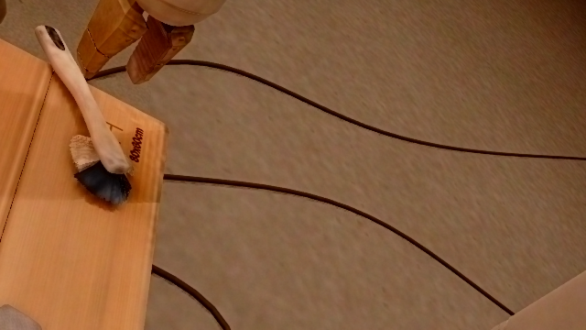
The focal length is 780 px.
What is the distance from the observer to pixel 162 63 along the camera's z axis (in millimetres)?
792

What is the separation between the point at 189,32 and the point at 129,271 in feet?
0.792

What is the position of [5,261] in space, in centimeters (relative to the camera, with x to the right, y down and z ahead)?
(-24.9, 8.3, 67.1)

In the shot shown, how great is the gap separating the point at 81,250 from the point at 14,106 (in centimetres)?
17.6

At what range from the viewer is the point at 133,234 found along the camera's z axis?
787 mm

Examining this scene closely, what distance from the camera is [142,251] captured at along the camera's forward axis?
780 millimetres

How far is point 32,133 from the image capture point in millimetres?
787

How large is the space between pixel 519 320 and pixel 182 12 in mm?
401

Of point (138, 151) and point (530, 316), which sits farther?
point (138, 151)

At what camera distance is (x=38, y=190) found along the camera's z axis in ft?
2.445

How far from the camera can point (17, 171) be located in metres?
0.743

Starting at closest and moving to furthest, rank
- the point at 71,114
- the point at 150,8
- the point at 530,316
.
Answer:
the point at 530,316 → the point at 150,8 → the point at 71,114

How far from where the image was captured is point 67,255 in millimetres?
718

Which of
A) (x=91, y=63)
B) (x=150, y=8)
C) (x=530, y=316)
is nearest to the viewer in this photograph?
(x=530, y=316)

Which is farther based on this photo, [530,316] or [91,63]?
[91,63]

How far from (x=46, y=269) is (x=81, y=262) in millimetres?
39

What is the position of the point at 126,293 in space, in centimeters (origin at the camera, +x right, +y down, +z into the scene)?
(-15.7, 12.2, 73.4)

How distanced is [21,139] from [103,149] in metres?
0.080

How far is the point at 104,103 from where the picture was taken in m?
0.888

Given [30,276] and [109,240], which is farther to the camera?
[109,240]

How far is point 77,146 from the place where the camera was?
0.790m

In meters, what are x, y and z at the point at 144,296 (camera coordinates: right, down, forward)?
(-0.143, 0.126, 0.745)

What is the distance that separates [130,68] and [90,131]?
78 millimetres
